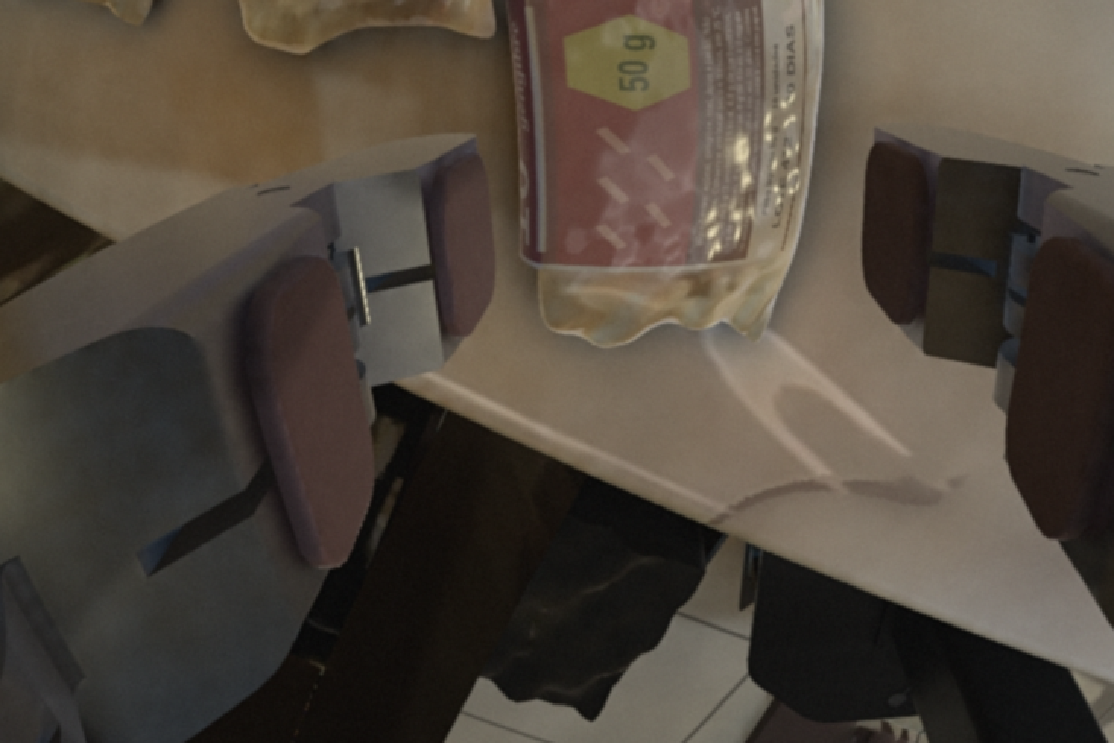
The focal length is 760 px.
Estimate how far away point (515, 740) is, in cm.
144.8
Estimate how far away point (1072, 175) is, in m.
0.09
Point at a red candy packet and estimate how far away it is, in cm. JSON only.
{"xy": [699, 128], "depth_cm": 15.4}
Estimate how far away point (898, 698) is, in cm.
102.1
